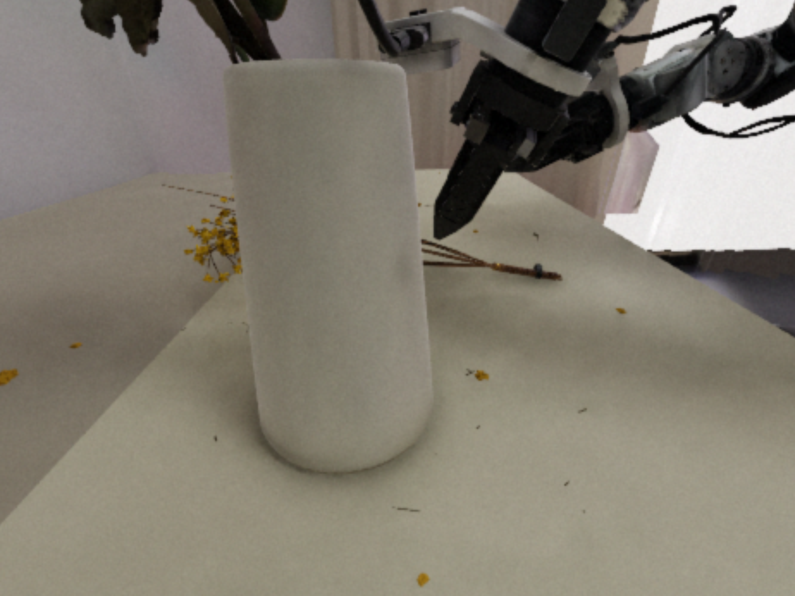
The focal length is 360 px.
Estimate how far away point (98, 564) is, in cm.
11.6
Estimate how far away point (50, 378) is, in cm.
19.7
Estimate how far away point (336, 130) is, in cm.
9.3
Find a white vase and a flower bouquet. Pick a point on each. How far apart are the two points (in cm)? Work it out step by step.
White vase: at (358, 414), depth ≈ 12.9 cm
Flower bouquet: at (229, 247), depth ≈ 22.4 cm
Difference across the image ≈ 11.7 cm
Depth difference = 22.4 - 12.9 = 9.5 cm
Straight-line distance = √(difference across the image² + depth difference²) = √(11.7² + 9.5²) = 15.1 cm
